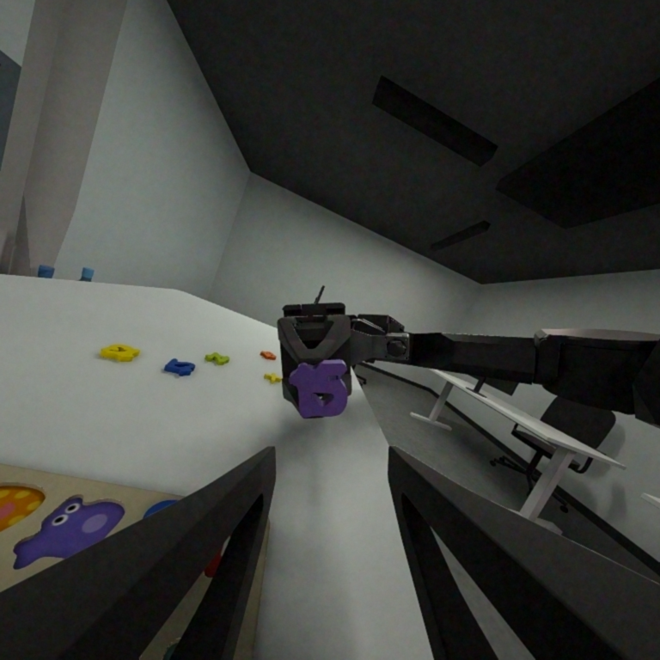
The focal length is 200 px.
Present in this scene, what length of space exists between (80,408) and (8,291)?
343 millimetres

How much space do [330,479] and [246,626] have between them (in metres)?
0.127

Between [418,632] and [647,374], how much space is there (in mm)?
383

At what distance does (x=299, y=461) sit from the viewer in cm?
23.2

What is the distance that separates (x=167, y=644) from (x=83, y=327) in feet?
1.331

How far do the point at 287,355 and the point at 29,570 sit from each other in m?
0.169

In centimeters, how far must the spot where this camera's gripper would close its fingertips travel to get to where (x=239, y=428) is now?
21.0

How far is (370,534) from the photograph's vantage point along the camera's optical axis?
184 mm

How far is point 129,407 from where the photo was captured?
210 mm

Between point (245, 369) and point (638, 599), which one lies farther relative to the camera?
point (245, 369)

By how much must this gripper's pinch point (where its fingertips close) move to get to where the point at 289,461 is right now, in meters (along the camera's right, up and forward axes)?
(-0.047, -0.096, 0.148)

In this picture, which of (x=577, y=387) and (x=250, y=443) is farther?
(x=577, y=387)

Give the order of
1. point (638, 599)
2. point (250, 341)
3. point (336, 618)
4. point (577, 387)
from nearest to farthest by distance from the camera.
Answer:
point (638, 599), point (336, 618), point (577, 387), point (250, 341)

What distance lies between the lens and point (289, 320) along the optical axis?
0.587ft

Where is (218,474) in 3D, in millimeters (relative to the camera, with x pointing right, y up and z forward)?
(-100, -130, 181)

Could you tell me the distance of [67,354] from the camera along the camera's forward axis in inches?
9.68

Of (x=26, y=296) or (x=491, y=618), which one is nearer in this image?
(x=26, y=296)

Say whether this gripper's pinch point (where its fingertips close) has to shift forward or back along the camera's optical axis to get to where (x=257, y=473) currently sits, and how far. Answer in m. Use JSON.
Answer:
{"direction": "back", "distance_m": 0.020}

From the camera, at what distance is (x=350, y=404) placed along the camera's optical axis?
43.3cm

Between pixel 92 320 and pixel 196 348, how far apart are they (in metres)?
0.159

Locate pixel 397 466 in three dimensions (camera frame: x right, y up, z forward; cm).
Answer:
(2.2, -4.5, 6.7)

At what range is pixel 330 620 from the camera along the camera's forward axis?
0.124 metres

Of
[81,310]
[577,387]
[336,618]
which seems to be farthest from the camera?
[81,310]

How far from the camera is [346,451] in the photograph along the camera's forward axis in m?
0.281

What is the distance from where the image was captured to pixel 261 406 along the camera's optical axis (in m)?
0.303

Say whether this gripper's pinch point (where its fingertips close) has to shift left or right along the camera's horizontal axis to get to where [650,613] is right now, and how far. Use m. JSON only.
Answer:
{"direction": "right", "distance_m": 0.032}

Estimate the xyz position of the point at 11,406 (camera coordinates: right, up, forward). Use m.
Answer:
(-0.263, -0.064, 0.166)
